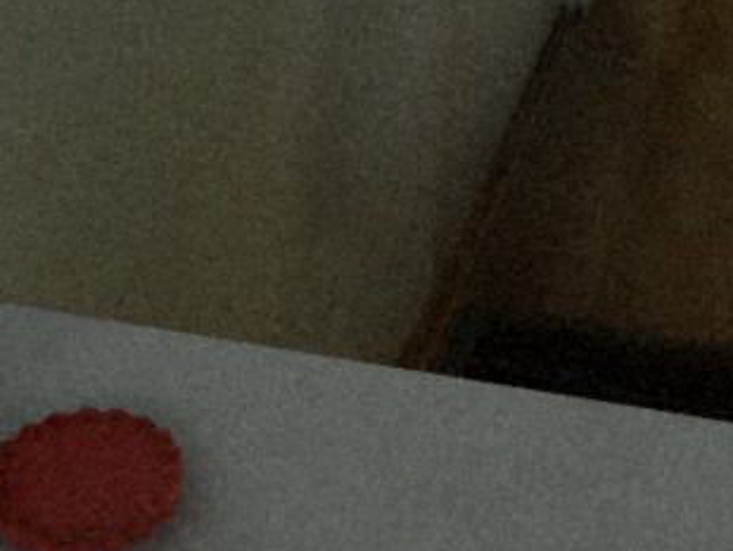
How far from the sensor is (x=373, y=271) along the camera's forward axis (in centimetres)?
109.4

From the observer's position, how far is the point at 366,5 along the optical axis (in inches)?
36.41

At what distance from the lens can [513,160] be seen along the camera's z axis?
1649 millimetres

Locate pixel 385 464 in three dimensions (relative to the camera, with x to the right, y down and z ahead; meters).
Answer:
(0.003, 0.033, 0.216)

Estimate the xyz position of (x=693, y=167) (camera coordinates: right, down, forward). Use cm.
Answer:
(42.6, -14.0, 168.1)

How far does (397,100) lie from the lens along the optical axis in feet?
3.513

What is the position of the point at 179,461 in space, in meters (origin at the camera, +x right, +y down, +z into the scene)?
(-0.031, 0.031, 0.207)

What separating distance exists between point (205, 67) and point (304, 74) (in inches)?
6.78

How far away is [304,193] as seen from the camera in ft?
2.798

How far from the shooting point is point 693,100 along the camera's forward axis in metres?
1.860

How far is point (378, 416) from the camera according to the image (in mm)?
227

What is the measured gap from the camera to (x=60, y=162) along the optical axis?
0.508 m

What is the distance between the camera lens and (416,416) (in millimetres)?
227
